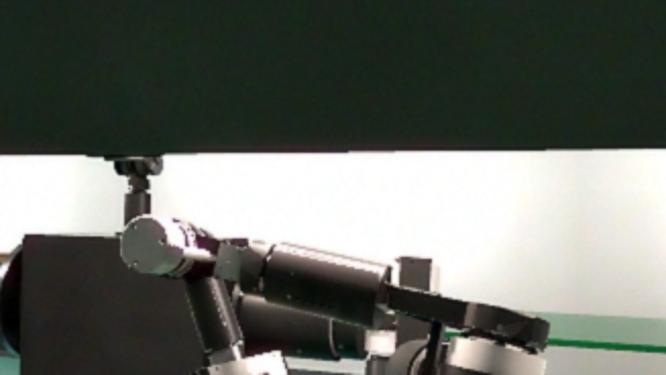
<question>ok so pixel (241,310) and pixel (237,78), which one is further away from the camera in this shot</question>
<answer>Pixel (241,310)</answer>
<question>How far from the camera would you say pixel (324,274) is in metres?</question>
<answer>0.670 m</answer>
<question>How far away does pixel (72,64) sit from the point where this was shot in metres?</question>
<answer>0.698 m</answer>
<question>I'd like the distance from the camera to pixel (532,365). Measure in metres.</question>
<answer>0.610 m</answer>
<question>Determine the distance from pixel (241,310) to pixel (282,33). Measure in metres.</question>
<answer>0.517 m</answer>
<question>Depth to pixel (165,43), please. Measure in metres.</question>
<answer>0.675 m</answer>
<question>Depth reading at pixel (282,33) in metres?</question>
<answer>0.648 m</answer>
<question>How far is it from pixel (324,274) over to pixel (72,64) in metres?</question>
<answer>0.319 m</answer>
